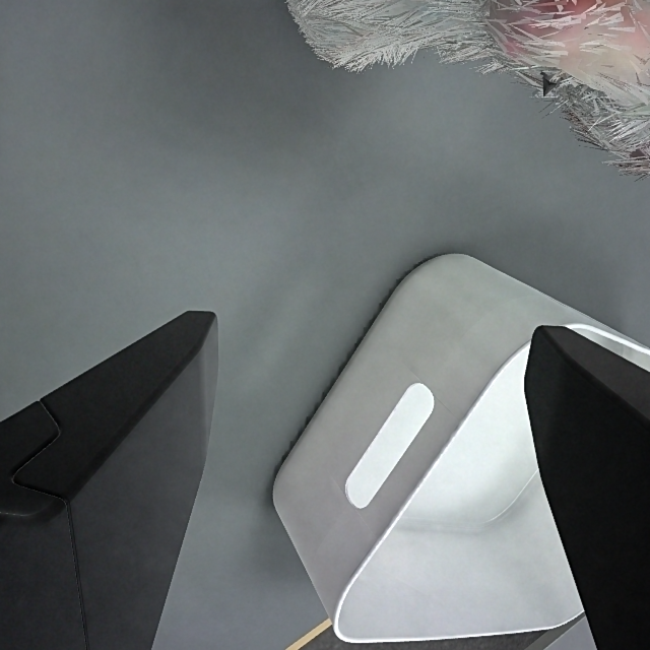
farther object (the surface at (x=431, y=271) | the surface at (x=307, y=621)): surface at (x=307, y=621)
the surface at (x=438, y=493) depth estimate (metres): 0.560
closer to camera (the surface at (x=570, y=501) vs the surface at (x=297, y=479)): surface at (x=570, y=501)
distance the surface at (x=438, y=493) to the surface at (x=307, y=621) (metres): 0.133
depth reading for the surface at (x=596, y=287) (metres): 0.526
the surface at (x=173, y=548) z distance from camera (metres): 0.090
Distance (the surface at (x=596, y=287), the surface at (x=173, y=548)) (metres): 0.482
